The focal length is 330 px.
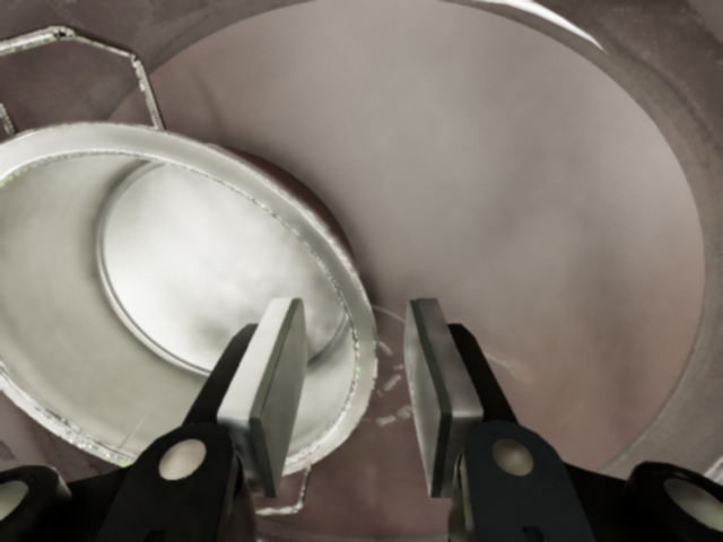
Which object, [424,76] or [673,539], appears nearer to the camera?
[673,539]

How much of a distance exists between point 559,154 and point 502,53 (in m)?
0.030

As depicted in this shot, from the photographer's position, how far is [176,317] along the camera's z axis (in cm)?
11.5

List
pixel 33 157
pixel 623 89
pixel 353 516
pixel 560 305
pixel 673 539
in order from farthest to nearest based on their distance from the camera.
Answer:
1. pixel 353 516
2. pixel 560 305
3. pixel 623 89
4. pixel 33 157
5. pixel 673 539

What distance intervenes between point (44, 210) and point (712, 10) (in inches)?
6.12

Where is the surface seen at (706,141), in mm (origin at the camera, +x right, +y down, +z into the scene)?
(88, -33, 84)

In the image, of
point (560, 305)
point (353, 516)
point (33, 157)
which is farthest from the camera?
point (353, 516)

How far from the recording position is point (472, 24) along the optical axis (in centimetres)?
7.7

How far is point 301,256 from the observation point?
0.102 metres

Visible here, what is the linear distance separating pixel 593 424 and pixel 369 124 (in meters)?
0.141

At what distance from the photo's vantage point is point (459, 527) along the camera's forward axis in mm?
45

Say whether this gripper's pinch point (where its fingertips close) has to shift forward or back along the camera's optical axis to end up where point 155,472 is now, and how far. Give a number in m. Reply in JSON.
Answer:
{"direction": "back", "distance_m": 0.046}

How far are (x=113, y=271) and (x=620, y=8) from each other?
0.506 ft

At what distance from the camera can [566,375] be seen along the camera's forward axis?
0.393ft

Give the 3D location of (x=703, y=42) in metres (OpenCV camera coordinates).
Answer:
(0.075, -0.050, 0.072)

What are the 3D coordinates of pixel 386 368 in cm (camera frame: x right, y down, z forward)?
(0.9, 3.6, 12.2)

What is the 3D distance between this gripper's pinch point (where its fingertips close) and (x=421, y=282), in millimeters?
30

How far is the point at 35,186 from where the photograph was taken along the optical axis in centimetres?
6.9

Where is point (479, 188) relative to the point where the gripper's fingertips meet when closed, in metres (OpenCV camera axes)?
(0.035, -0.037, 0.006)

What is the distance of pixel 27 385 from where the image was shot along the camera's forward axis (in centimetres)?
8.6

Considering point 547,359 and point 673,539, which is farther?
point 547,359

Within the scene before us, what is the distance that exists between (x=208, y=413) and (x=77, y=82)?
3.58 inches

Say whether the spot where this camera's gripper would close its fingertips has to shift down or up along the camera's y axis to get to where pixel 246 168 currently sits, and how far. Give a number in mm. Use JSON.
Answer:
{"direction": "up", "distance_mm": 32}

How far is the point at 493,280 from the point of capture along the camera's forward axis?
104 millimetres

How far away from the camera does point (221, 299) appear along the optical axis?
11.0cm

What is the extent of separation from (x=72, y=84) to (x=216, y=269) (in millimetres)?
59

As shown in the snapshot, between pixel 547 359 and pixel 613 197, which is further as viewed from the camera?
pixel 547 359
